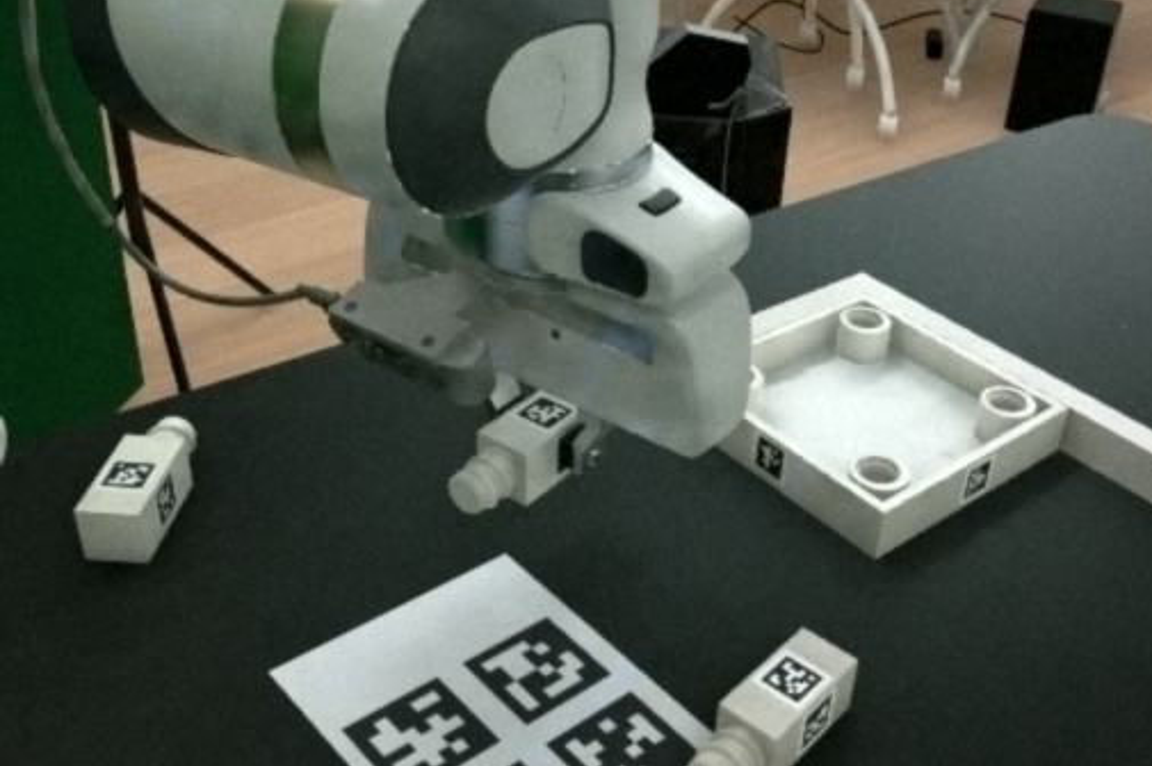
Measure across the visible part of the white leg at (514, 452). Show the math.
Physical span ≈ 4.1 cm
Opposite edges: (492, 421), (542, 492)
Apparent span = sqrt((542 - 492)^2 + (492 - 421)^2) = 87 px
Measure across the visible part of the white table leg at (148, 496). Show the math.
Physical span ≈ 4.1 cm
Opposite edges: (101, 469), (176, 512)
Apparent span = sqrt((176 - 101)^2 + (512 - 469)^2) = 86 px
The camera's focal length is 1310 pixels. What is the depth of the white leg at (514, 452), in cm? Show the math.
Distance from the camera = focal length * physical span / apparent span = 1310 * 4.1 / 87 = 61.7 cm
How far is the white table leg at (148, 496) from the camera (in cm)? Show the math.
Distance from the camera = focal length * physical span / apparent span = 1310 * 4.1 / 86 = 62.5 cm
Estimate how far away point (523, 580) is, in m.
0.644
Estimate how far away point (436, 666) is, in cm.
59.1
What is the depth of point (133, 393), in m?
1.967
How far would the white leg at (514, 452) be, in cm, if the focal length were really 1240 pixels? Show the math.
Distance from the camera = focal length * physical span / apparent span = 1240 * 4.1 / 87 = 58.4 cm
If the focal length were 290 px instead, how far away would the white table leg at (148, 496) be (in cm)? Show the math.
Distance from the camera = focal length * physical span / apparent span = 290 * 4.1 / 86 = 13.8 cm
